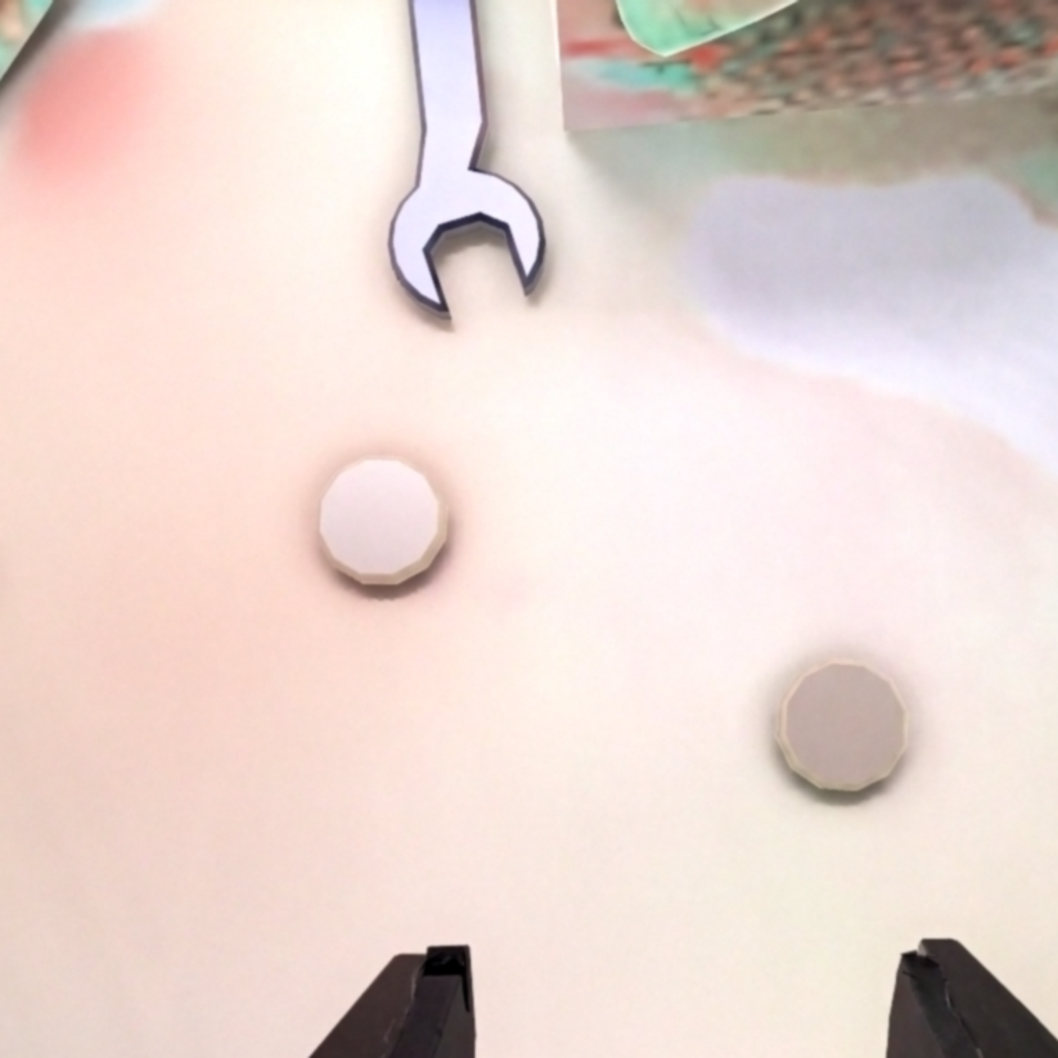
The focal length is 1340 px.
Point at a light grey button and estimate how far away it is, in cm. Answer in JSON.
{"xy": [841, 729], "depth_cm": 16.3}
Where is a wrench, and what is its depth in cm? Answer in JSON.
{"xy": [460, 128], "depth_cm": 17.6}
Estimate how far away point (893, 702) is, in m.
0.164
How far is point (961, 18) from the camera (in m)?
0.164
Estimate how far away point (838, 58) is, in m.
0.170
